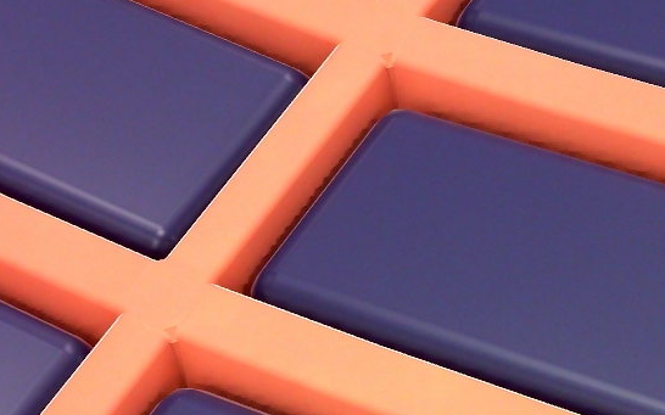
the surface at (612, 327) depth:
474 mm
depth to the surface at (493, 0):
539 mm
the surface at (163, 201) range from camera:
514 mm
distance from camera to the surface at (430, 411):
464 mm
